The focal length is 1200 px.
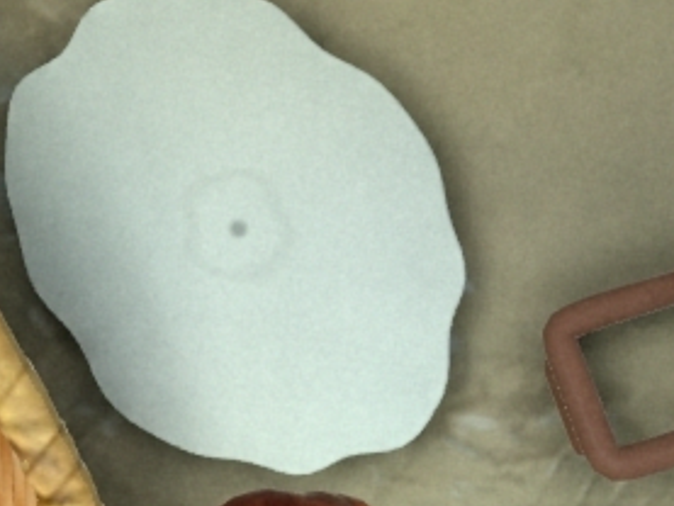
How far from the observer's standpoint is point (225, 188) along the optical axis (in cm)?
21.7

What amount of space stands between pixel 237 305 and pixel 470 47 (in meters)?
0.067

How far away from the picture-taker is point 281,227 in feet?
0.711

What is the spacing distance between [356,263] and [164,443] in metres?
0.049

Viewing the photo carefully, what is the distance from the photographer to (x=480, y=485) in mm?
223

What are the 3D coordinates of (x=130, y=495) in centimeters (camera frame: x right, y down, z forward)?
(-3.8, 4.5, 22.1)

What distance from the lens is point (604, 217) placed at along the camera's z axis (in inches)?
9.02

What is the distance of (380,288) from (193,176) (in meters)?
0.039

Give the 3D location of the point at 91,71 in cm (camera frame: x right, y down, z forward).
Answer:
(-4.4, -3.2, 21.8)

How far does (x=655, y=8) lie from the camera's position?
233 mm

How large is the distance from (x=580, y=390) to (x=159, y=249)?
0.258 feet

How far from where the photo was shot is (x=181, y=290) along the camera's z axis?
21.5 centimetres

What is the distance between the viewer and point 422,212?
21.8cm

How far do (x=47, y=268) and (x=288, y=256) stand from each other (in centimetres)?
4.3

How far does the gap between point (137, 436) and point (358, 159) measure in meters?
0.065

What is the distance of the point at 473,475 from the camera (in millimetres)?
224

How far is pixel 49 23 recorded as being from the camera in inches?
9.00

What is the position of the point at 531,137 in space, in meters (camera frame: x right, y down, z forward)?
(0.037, -0.022, 0.230)
